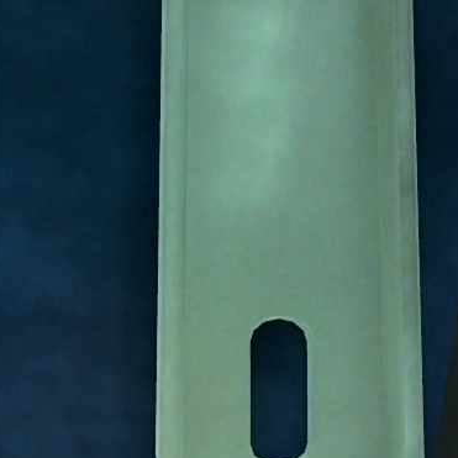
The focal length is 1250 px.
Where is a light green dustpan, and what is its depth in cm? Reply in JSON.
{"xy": [304, 220], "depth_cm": 11.8}
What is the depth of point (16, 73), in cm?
14.2
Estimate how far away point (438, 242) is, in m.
0.14
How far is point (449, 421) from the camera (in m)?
0.10
